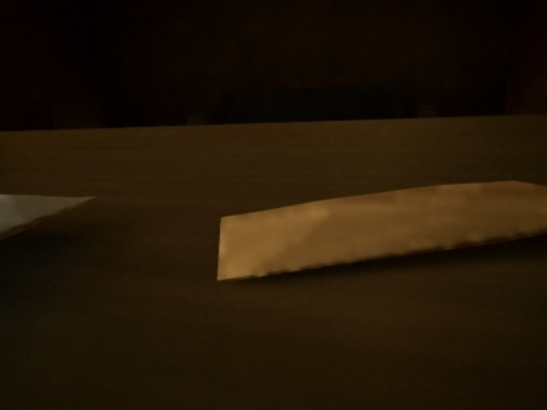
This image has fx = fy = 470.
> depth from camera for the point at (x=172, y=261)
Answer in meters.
0.185 m
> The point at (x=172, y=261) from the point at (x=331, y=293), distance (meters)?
0.068 m
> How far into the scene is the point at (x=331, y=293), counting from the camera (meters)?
0.150 m
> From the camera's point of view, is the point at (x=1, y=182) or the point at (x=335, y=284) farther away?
the point at (x=1, y=182)
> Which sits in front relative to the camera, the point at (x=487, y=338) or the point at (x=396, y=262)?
the point at (x=487, y=338)
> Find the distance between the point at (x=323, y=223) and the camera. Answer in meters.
0.188 m
